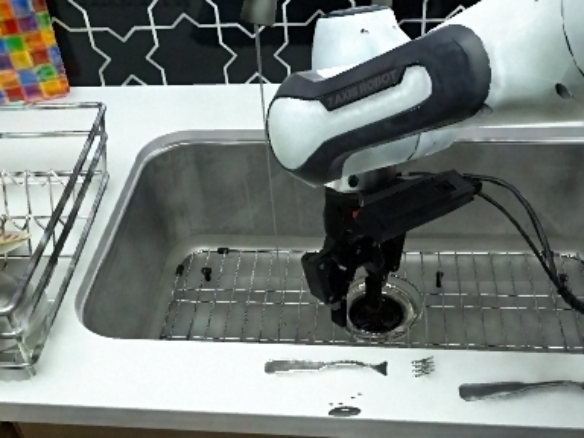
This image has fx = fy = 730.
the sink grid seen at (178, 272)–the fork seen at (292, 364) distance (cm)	47.7
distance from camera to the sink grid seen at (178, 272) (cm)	119.1
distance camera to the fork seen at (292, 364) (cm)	75.6
